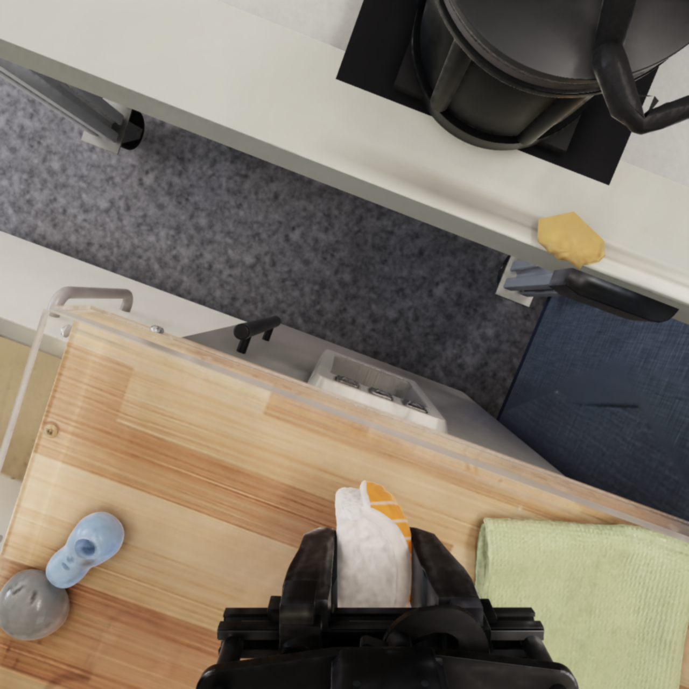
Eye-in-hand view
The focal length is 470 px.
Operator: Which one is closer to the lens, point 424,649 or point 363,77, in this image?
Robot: point 424,649
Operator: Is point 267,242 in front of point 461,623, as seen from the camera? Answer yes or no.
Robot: no
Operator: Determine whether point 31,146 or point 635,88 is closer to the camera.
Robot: point 635,88
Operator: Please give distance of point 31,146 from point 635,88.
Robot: 870 millimeters
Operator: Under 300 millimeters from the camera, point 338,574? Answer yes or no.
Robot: yes
